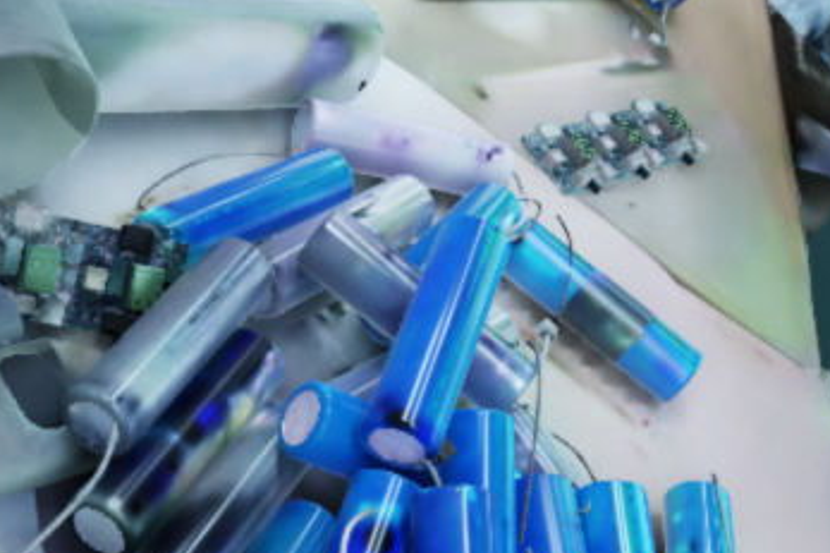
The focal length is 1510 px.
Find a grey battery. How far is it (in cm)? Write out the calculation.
Pixel: (221, 539)
Endpoints: (180, 500), (245, 552)
Size in the image = sqrt((245 - 180)**2 + (552 - 500)**2) = 83 px
Physical size ~ 1.8 cm
Distance = focal length * physical size / size in the image = 1510 * 1.8 / 83 = 32.7 cm
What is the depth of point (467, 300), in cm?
34.6
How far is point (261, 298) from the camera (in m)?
0.364
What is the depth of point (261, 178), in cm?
39.0
